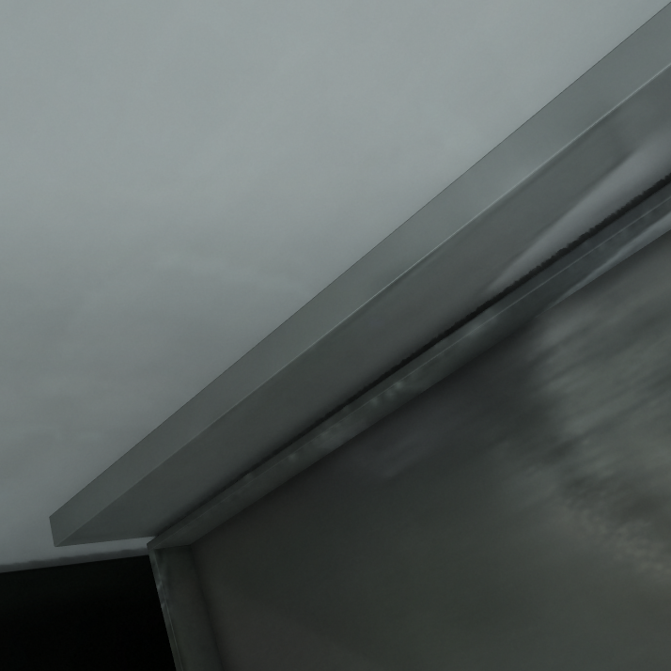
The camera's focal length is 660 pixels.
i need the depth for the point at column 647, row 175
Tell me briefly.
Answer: About 268 mm.
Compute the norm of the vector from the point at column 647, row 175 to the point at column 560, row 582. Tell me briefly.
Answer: They're about 180 mm apart.
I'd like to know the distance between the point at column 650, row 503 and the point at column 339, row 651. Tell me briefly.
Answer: It's about 185 mm.
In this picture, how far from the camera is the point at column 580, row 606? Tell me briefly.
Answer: 292 mm.
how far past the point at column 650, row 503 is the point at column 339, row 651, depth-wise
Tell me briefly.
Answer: Depth difference is 82 mm.
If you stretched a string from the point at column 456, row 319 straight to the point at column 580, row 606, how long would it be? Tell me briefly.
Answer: The distance is about 138 mm.
